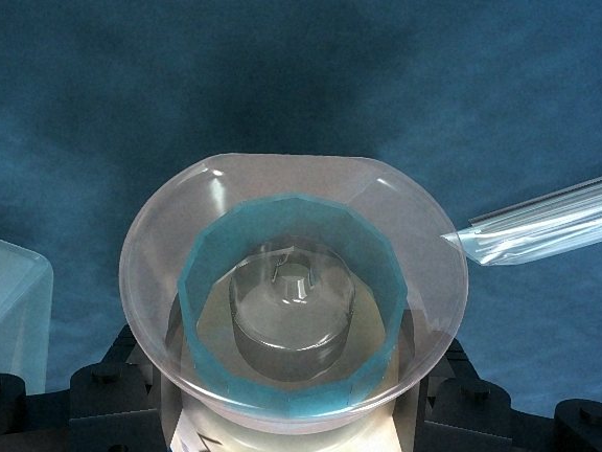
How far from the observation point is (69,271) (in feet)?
0.702

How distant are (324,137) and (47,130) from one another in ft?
0.218

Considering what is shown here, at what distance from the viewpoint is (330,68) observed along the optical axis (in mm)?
139

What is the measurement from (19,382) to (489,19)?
0.354ft

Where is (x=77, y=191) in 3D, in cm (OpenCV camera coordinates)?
(-6.0, -0.9, 17.8)

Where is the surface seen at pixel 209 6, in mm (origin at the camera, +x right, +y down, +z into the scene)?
(-18, -42, 127)

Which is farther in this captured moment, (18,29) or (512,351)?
(512,351)

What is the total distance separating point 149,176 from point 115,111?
0.079 ft

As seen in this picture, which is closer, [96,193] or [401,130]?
[401,130]

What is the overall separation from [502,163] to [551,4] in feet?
0.154

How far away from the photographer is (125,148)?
0.531 ft

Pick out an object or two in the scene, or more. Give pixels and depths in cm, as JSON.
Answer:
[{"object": "clear wrapped straw", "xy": [565, 215], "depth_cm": 16.6}]

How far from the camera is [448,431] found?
0.301ft

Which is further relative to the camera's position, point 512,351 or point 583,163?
point 512,351

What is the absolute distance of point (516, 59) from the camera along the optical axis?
5.35 inches

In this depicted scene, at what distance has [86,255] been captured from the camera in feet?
0.674

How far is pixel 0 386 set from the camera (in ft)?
0.347

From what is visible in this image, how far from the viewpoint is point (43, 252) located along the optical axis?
20.4 cm
